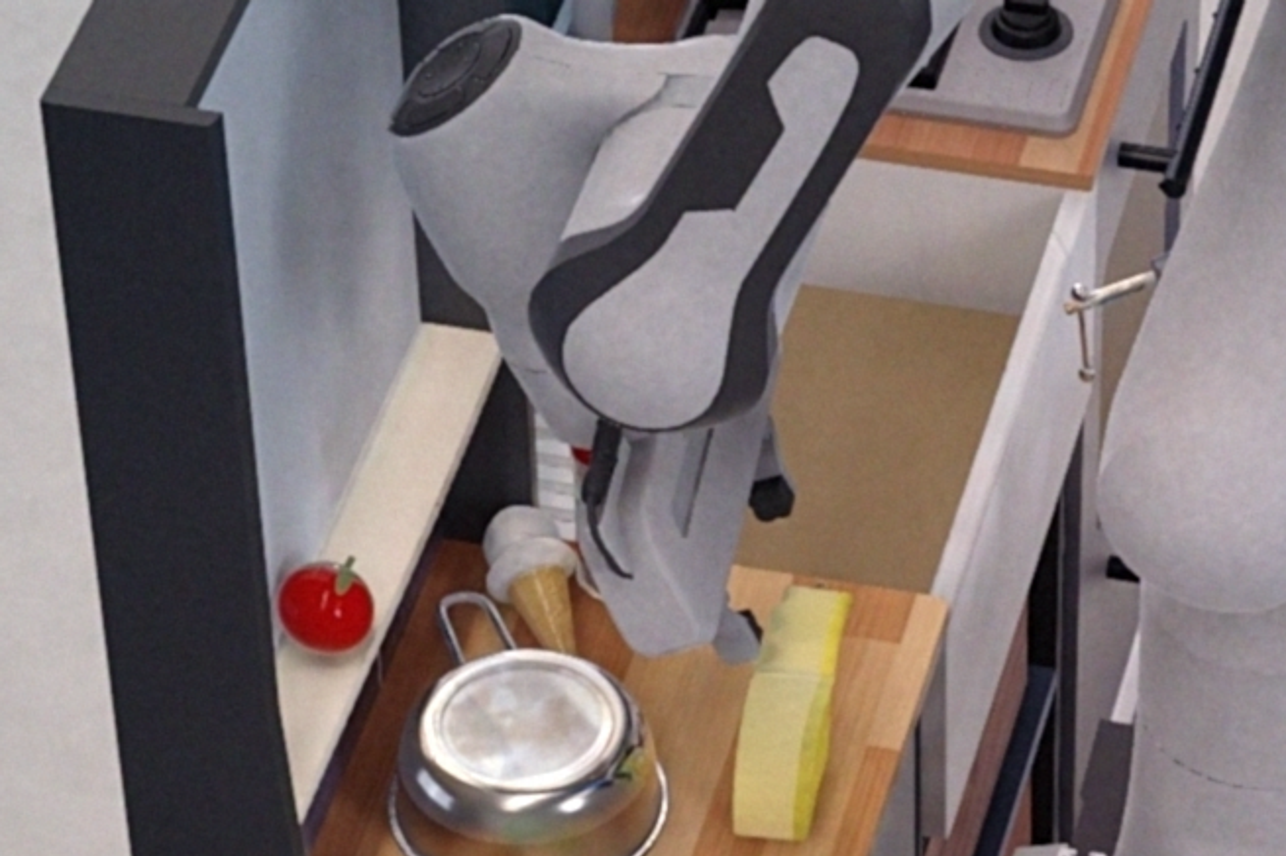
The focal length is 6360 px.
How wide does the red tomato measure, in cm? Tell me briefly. Edge to edge, the red tomato spans 4 cm.
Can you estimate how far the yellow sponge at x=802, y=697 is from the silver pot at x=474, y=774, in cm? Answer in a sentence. The Euclidean distance from the silver pot at x=474, y=774 to the yellow sponge at x=802, y=697 measures 15 cm.
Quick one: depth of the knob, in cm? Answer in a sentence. The z-distance from the camera to the knob is 325 cm.
